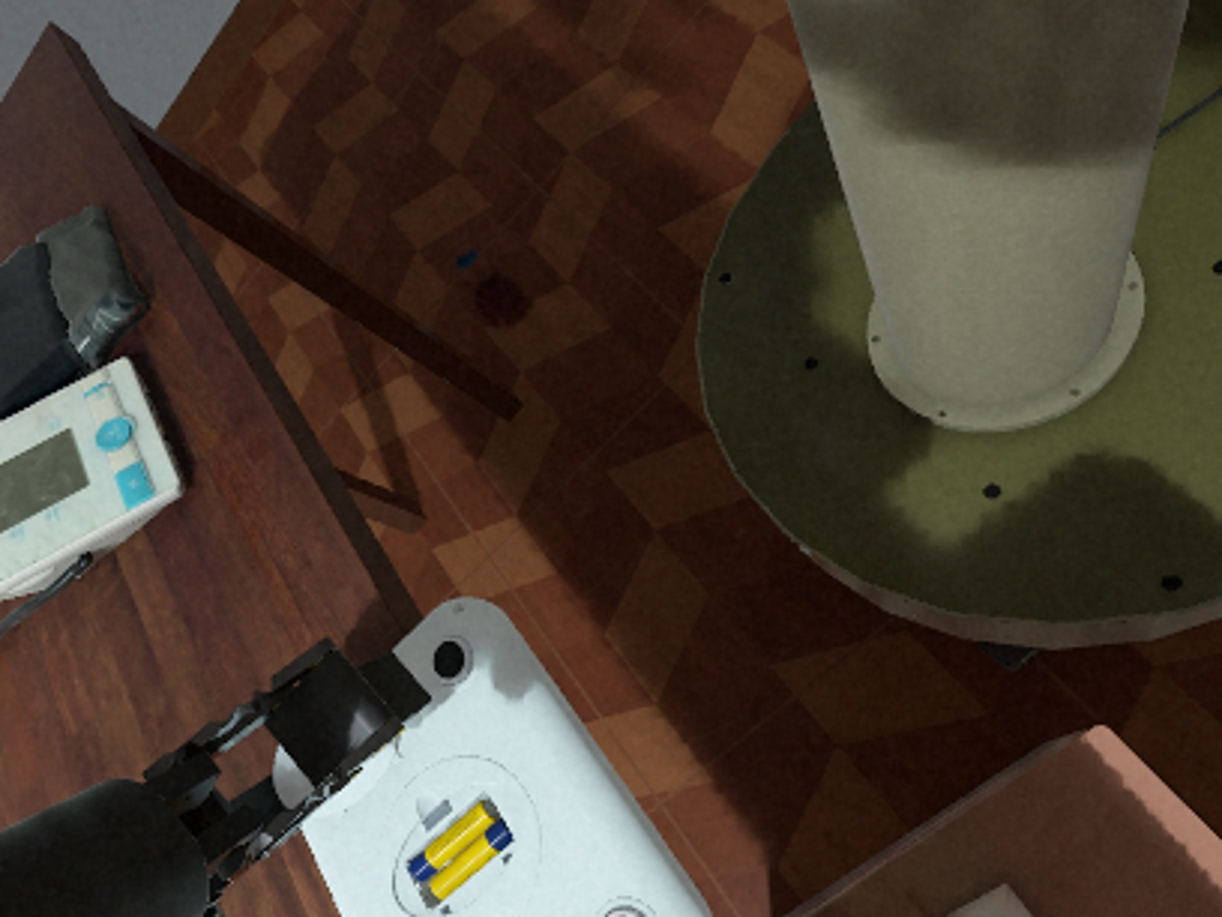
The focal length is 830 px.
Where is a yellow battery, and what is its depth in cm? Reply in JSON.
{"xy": [456, 843], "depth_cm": 32.9}
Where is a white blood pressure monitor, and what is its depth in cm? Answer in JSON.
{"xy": [49, 477], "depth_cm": 49.0}
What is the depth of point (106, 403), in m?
0.508
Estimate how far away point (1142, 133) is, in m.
0.402
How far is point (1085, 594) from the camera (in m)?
0.610
